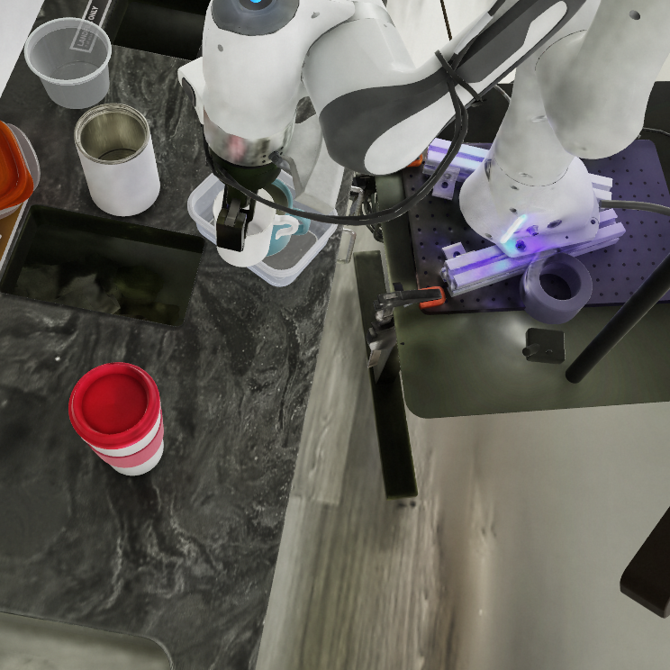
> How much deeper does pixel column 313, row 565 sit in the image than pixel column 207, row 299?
71.9 centimetres
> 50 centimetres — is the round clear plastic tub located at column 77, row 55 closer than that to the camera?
No
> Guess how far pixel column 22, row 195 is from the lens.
107.1 centimetres
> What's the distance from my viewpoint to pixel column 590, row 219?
127.0 centimetres
